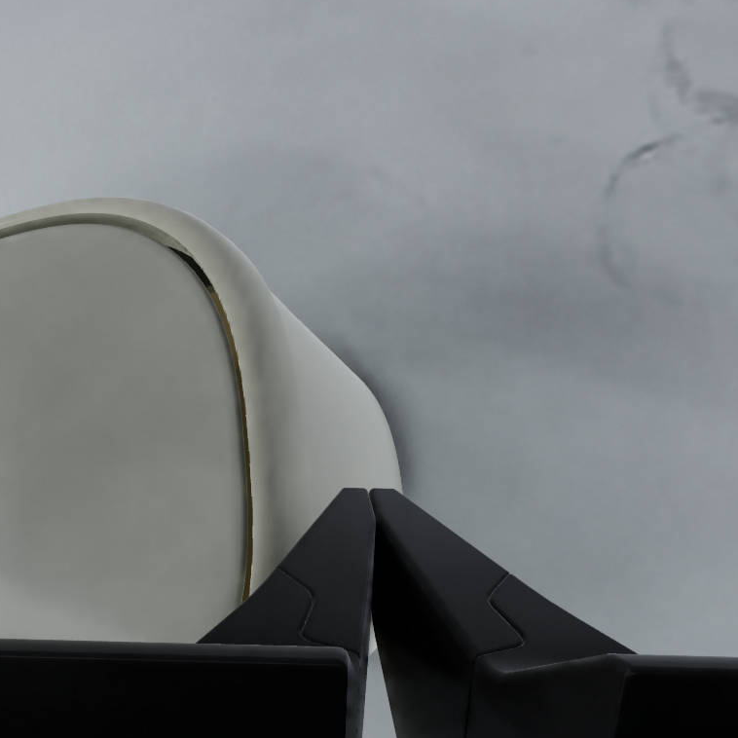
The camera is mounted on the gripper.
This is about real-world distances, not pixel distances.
The spot at (304,602) from the spot at (85,623), distance? About 7.4cm.
Give me the depth of the spot at (624,34). About 27.0cm.
The spot at (85,623) or the spot at (304,602), farther from camera? The spot at (85,623).
In the actual world, the spot at (248,342) is how far from the spot at (624,34)? About 21.8cm.
What's the distance to the spot at (349,578) from the camera position? About 7.6cm.
How far does the spot at (267,204) lie from the point of view of this shot? About 29.0cm.
So how far is the spot at (162,493) from the spot at (267,204)? About 18.9cm.
